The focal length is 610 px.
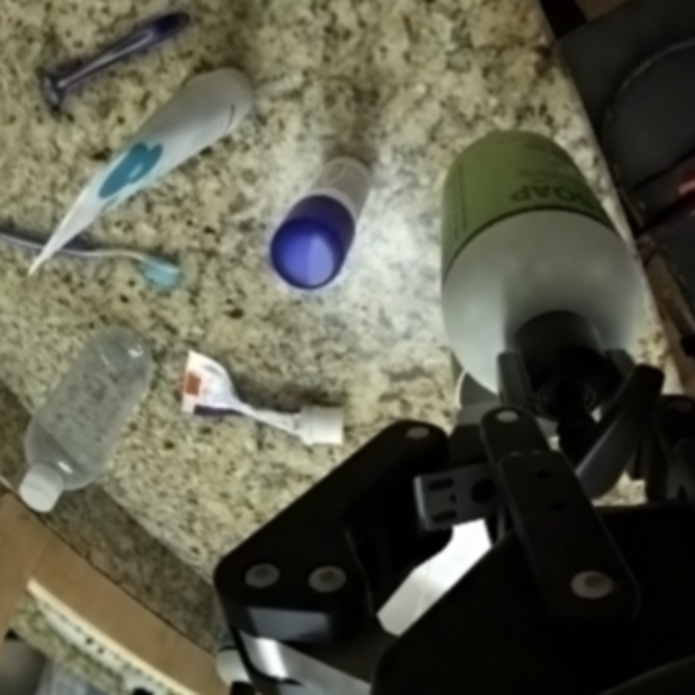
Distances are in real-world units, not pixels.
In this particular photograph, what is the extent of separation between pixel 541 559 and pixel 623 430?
0.05m

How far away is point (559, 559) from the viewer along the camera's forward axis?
0.244 feet

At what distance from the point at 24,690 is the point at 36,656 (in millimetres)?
35

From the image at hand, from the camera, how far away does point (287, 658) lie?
84mm

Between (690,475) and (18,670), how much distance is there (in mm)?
559

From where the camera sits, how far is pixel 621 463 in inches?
4.84

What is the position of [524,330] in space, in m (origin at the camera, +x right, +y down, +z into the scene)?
(0.049, -0.004, 0.166)

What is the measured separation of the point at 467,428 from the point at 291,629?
2.57 inches

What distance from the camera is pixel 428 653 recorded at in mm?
71

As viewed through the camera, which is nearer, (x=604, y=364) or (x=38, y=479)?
(x=604, y=364)

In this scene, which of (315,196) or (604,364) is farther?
(315,196)

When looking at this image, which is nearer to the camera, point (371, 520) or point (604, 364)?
point (371, 520)

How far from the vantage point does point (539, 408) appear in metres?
0.16

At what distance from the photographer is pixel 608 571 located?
0.07 meters

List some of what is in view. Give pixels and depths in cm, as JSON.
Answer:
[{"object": "purple razor", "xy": [151, 34], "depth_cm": 32.6}, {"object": "clear bottle", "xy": [75, 453], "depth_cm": 37.4}]

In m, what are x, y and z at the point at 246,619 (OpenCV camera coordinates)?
(-0.016, 0.039, 0.083)

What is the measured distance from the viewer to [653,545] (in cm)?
8.2

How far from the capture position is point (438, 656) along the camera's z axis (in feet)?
0.23
